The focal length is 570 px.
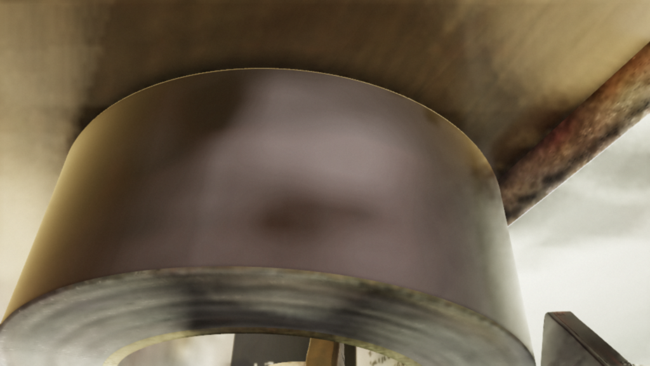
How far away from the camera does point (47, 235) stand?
118 mm

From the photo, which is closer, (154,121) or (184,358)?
(154,121)

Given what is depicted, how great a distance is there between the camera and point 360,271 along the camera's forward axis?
0.096 metres

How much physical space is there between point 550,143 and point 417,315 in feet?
0.257

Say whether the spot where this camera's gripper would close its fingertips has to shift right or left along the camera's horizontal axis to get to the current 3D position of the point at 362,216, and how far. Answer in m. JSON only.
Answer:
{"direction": "left", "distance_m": 0.026}

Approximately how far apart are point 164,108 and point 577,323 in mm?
117

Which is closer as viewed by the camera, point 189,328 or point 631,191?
point 189,328

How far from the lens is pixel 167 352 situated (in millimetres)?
168

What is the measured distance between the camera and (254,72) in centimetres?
12.2

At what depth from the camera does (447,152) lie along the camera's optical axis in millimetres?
126

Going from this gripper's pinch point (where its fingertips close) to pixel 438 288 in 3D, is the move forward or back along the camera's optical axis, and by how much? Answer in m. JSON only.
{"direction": "back", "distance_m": 0.066}

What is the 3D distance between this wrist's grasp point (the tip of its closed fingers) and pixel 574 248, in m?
0.055

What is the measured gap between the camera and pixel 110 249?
10.1cm

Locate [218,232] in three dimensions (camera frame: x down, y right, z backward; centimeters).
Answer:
(0.8, -1.8, -9.7)

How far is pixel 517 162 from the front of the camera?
16.9cm

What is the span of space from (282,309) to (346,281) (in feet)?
0.052

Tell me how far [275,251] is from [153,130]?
1.62 inches

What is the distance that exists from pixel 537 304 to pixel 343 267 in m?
0.153

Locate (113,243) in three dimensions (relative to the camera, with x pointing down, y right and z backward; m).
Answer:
(0.011, -0.038, -0.101)

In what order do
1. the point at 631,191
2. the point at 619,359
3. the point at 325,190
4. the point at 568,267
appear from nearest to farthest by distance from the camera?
the point at 325,190, the point at 619,359, the point at 631,191, the point at 568,267

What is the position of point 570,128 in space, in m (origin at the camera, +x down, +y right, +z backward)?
(-0.014, 0.066, -0.152)

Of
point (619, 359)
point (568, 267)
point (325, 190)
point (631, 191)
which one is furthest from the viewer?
point (568, 267)

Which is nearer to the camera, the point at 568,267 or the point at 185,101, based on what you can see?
the point at 185,101

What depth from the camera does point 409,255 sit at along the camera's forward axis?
0.102 metres

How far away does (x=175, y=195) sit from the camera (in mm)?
104

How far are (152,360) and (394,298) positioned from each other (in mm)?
92

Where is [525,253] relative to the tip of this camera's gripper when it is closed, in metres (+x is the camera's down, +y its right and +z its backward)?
(-0.021, 0.032, -0.017)
